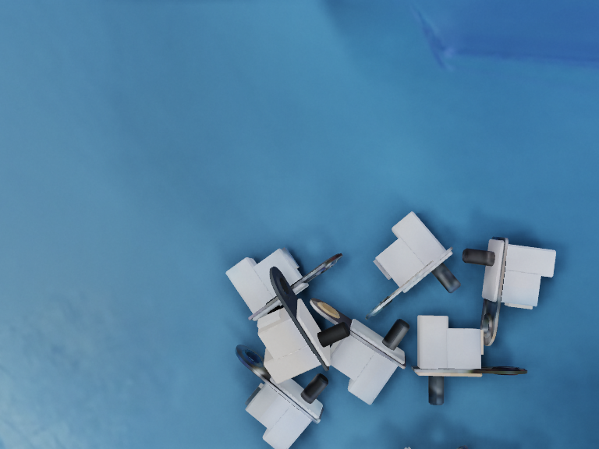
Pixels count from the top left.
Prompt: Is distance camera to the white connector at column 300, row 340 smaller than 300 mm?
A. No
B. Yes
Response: B

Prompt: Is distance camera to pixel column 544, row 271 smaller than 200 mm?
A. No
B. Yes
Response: A

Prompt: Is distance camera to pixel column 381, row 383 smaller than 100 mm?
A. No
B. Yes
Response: A

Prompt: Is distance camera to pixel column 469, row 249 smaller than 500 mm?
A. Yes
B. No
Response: A

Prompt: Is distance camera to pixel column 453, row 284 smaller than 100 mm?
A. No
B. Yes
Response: A

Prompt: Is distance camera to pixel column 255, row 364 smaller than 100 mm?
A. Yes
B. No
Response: B

